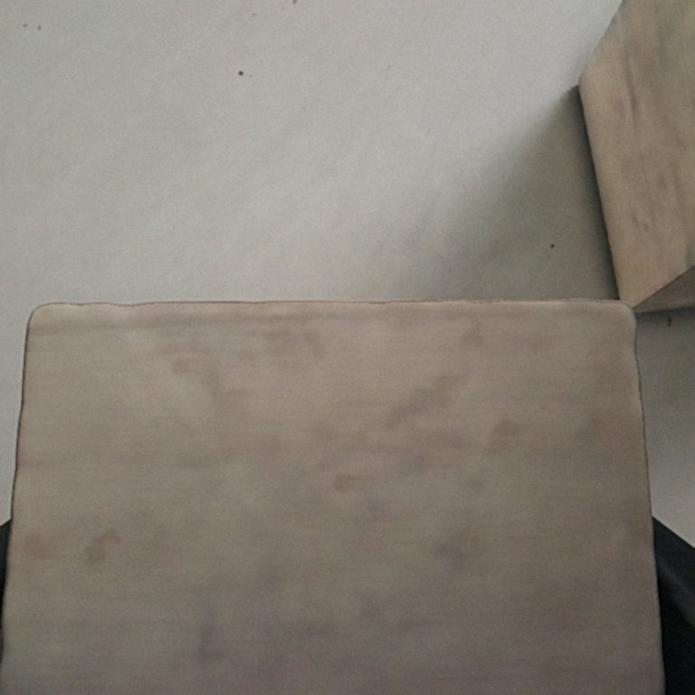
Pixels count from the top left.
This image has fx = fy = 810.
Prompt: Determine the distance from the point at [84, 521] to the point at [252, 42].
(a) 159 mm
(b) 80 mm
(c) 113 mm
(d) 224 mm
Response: d

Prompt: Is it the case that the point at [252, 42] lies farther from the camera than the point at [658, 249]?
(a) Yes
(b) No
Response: a

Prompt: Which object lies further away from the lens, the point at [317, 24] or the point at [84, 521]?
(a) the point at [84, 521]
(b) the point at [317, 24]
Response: b

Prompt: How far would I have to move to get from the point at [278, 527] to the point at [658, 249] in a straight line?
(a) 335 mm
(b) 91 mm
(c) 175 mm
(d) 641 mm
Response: c

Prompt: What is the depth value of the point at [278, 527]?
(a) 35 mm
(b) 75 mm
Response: b

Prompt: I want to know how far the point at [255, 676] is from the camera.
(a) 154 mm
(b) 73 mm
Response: b

